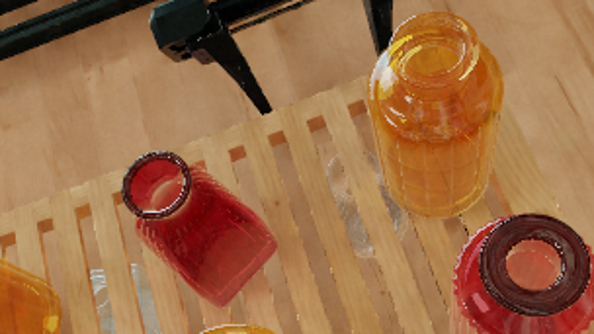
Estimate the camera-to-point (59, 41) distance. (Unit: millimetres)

approximately 716 mm

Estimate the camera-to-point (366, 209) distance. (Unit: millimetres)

approximately 401 mm

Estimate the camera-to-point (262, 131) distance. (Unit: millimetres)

approximately 435 mm

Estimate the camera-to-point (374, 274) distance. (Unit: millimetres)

approximately 556 mm

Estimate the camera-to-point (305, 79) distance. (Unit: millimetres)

approximately 642 mm

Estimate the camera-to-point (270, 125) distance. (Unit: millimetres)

approximately 435 mm

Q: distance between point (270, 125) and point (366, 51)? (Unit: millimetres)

approximately 234 mm

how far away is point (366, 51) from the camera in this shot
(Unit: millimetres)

approximately 641 mm

